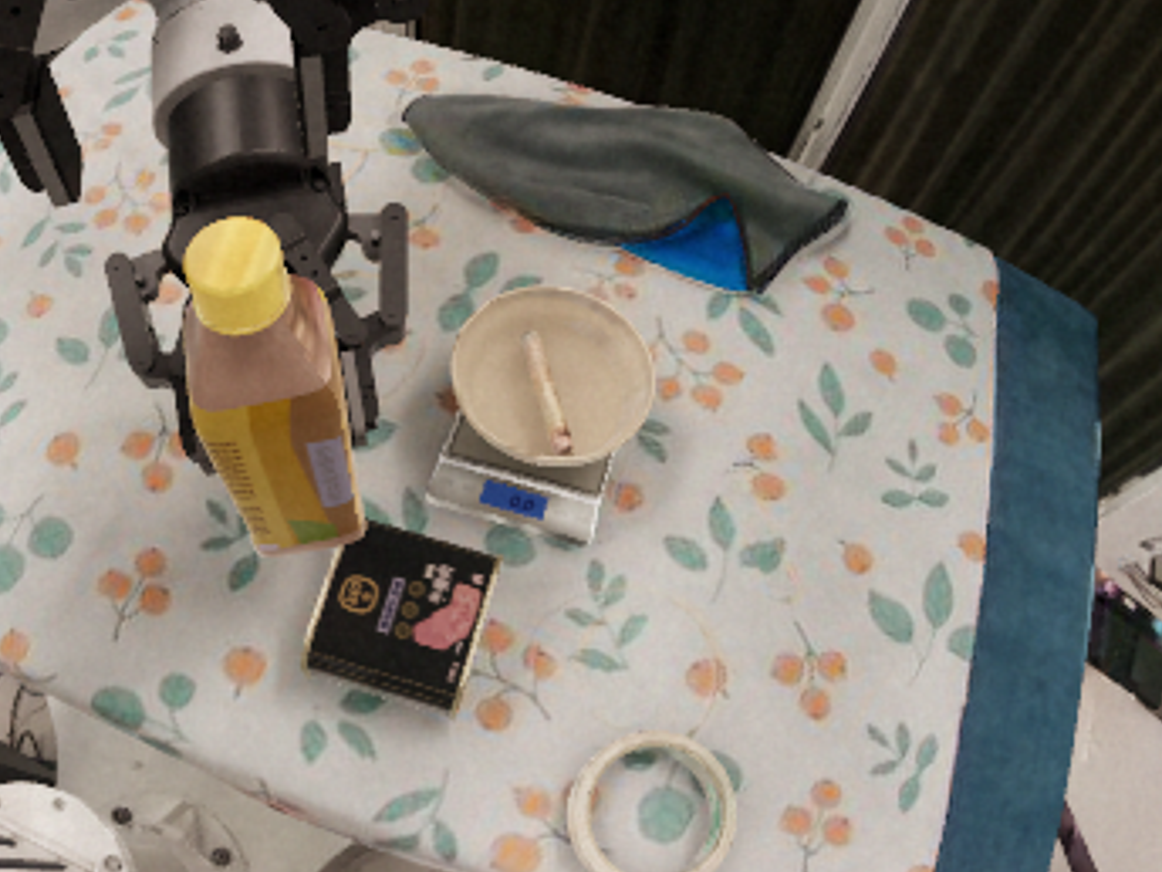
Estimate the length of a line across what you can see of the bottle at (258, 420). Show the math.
Physical span ≈ 5.4 cm
Edges: (195, 431), (344, 406)
Span in pixels = √((344 - 195)² + (431 - 406)²) = 151 px
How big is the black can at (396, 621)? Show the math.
Physical span ≈ 9.0 cm
Edges: (376, 695), (421, 534)
Span in pixels = √((421 - 376)² + (695 - 534)²) = 167 px
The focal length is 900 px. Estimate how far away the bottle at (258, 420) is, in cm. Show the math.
Depth = focal length · physical span / span in pixels = 900 · 5.4 / 151 = 32.2 cm
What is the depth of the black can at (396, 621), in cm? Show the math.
Depth = focal length · physical span / span in pixels = 900 · 9.0 / 167 = 48.5 cm
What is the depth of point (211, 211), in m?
0.361
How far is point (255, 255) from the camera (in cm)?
25.4
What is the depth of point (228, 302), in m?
0.253
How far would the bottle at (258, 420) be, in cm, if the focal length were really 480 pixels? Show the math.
Depth = focal length · physical span / span in pixels = 480 · 5.4 / 151 = 17.2 cm
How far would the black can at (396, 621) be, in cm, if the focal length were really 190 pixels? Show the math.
Depth = focal length · physical span / span in pixels = 190 · 9.0 / 167 = 10.2 cm
